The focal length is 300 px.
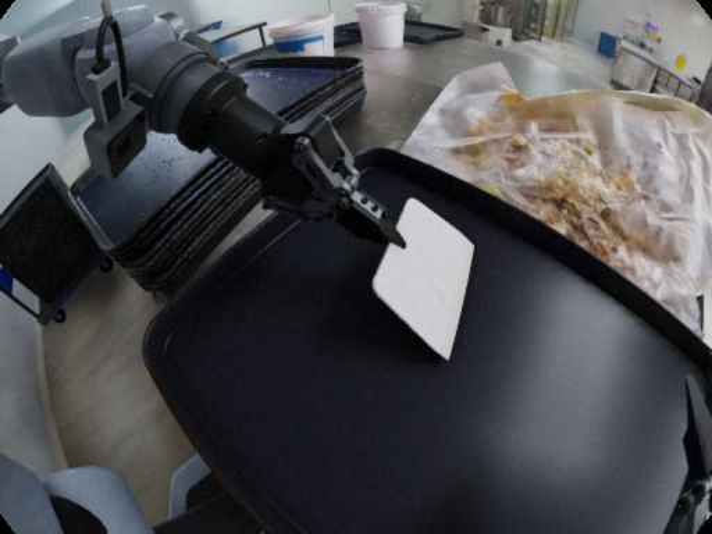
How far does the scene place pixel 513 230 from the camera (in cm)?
31.7

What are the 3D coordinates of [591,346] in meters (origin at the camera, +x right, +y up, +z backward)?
(0.238, -0.081, -0.228)

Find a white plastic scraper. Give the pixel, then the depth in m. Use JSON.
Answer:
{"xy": [434, 280], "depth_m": 0.253}

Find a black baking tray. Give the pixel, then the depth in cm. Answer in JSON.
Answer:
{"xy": [198, 185], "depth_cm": 33.4}

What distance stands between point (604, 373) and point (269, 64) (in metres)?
0.916

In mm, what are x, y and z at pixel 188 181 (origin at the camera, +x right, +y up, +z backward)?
(-208, 106, -320)

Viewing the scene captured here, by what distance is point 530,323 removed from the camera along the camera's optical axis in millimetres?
254

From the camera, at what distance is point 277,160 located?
0.648ft

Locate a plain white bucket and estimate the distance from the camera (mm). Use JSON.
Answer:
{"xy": [388, 34], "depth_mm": 886}

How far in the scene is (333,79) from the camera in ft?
1.520

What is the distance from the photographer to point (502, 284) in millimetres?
282

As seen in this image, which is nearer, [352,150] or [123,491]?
[123,491]

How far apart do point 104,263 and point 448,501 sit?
2.073 meters

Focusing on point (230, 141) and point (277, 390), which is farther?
point (277, 390)

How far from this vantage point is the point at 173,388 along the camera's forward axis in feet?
0.762

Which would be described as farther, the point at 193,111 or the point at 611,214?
the point at 611,214

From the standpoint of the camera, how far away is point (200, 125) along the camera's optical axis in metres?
0.169

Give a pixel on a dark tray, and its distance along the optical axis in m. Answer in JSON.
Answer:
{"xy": [167, 276], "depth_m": 0.334}

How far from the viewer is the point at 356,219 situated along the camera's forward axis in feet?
0.733

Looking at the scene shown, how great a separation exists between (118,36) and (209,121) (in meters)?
0.091

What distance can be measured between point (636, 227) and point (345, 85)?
57.6 centimetres
